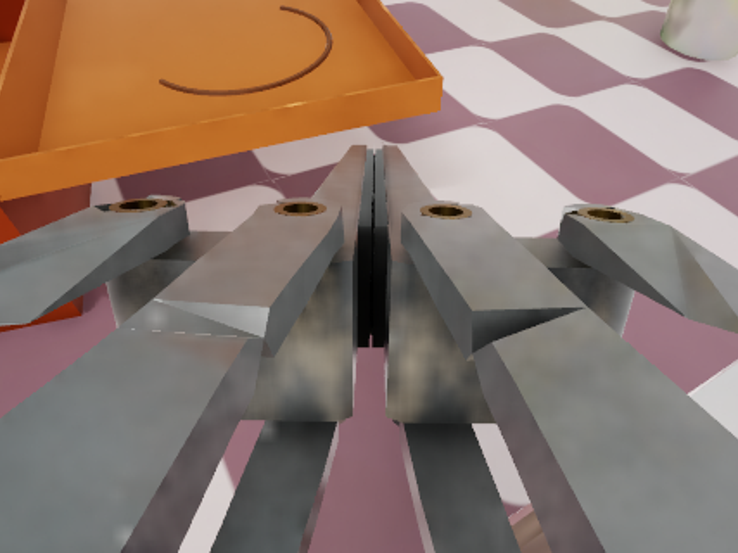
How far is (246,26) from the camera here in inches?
7.61

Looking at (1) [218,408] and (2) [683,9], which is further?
(2) [683,9]

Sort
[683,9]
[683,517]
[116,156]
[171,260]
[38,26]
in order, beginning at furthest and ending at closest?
[683,9]
[38,26]
[116,156]
[171,260]
[683,517]

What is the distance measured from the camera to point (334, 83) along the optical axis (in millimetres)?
164

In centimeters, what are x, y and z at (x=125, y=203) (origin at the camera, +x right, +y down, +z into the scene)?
(-2.8, -0.8, 5.3)

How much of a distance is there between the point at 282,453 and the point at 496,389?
0.04 m

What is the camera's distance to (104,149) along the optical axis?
12.9 cm

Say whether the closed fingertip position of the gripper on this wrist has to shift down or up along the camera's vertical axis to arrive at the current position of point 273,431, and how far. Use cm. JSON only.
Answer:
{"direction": "down", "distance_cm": 4.6}

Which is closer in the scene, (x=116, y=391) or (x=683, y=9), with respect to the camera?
(x=116, y=391)

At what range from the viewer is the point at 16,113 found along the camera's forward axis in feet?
0.48

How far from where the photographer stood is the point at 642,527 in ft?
0.05

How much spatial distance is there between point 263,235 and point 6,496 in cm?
2.9

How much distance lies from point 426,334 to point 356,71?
0.14 metres

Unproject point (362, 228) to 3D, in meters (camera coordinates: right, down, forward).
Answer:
(-0.001, -0.007, 0.064)

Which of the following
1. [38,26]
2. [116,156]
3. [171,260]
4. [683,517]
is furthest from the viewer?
[38,26]

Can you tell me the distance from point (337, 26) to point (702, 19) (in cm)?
31.1

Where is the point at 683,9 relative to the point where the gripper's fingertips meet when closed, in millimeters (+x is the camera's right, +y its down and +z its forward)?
(239, -177, 211)

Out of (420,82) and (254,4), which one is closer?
(420,82)

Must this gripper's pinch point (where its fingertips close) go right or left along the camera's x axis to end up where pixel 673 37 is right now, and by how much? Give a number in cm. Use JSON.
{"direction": "right", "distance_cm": 24.1}

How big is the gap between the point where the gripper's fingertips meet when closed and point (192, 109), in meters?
0.07

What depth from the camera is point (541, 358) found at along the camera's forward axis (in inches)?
1.00

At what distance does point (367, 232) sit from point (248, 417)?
2.9cm

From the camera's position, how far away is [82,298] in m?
0.18

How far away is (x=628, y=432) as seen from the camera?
2.0 centimetres

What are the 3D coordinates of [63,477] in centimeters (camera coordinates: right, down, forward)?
(-1.2, 0.8, 1.8)

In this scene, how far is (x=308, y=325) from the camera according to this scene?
5.3 centimetres
